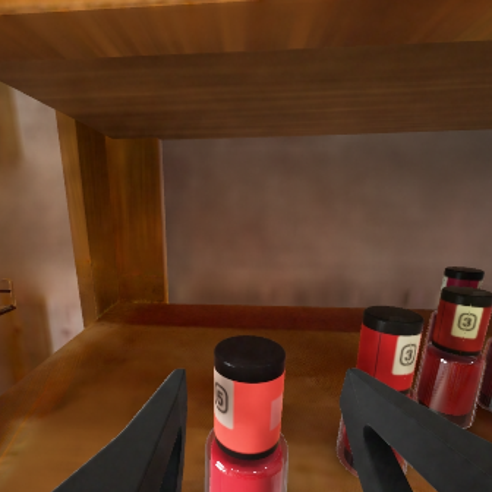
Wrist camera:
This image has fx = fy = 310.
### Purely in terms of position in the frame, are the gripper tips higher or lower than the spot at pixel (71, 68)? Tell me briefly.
The gripper tips are lower in the frame.

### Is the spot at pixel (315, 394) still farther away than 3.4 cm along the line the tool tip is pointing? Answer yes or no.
Yes

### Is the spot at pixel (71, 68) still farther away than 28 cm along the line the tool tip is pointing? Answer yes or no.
No

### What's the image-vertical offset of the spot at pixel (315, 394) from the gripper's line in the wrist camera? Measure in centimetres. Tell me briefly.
Jog 8.4 cm down.

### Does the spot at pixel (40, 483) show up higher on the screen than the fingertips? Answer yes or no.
No.

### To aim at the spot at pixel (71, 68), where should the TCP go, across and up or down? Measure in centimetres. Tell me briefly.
Roughly 9.7 cm left and 9.6 cm up.

